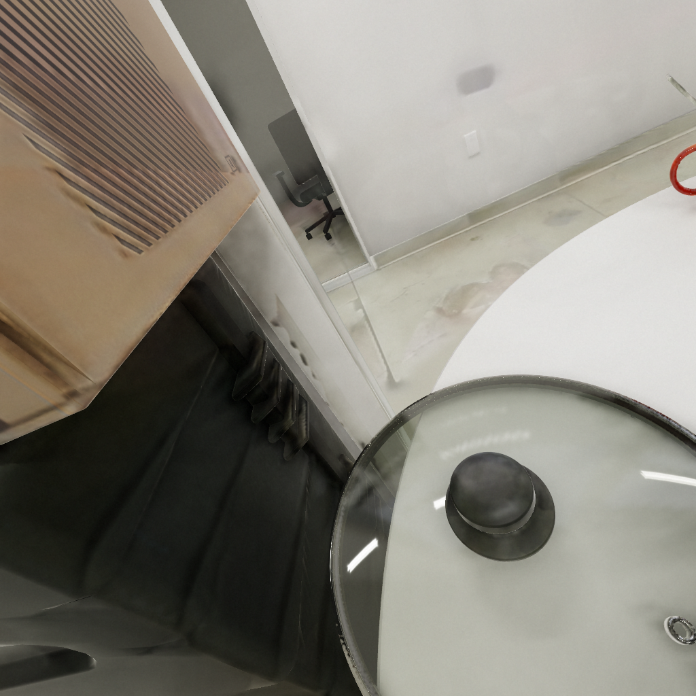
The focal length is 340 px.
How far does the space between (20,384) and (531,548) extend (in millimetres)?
238

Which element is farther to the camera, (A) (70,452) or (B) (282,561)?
(B) (282,561)

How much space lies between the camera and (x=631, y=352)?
0.275 m

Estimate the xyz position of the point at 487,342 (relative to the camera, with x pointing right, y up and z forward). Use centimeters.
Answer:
(14.3, 0.6, 35.2)

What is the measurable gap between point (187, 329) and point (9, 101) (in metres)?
0.203

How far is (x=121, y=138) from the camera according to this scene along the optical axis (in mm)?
205

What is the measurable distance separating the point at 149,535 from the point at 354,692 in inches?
12.61

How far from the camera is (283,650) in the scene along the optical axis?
289mm

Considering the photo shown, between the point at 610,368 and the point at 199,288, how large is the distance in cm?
37.6

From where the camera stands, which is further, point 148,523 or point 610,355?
point 610,355

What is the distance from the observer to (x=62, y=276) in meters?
0.140

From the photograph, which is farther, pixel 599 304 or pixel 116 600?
pixel 599 304

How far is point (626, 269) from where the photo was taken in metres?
0.343

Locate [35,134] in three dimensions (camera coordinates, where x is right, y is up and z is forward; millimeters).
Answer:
(-138, 95, 152)

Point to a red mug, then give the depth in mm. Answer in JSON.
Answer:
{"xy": [677, 185], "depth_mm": 359}

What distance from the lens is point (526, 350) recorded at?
0.322 metres

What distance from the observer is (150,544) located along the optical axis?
0.216 meters

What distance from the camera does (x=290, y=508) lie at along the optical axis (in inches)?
15.03
